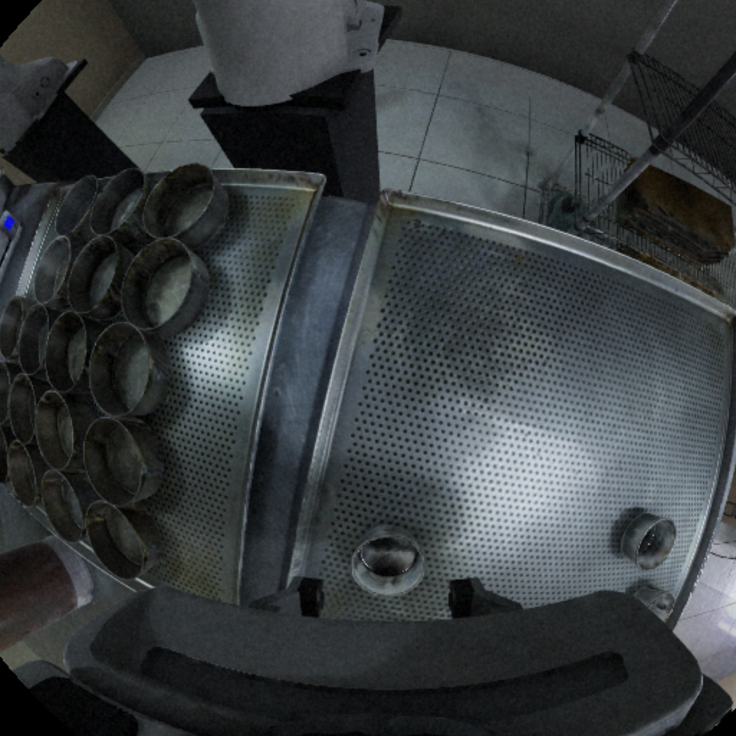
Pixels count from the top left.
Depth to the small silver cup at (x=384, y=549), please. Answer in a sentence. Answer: From the viewpoint of this photo, the small silver cup at (x=384, y=549) is 19.6 cm away.
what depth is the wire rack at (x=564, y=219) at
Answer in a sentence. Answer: Relative to the camera, the wire rack at (x=564, y=219) sits at a depth of 85.3 cm.
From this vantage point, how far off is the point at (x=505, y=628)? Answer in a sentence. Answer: The point at (x=505, y=628) appears at a camera distance of 8.7 cm.
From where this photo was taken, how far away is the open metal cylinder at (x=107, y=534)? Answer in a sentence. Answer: Measured from the camera, the open metal cylinder at (x=107, y=534) is 20.5 cm away.
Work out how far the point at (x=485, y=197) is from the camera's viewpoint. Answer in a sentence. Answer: Along the camera's viewing axis, the point at (x=485, y=197) is 115.3 cm out.
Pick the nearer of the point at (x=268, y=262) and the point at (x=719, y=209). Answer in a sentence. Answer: In the comparison between the point at (x=268, y=262) and the point at (x=719, y=209), the closer to the camera is the point at (x=268, y=262).
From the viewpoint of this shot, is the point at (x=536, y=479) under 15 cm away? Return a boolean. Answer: false
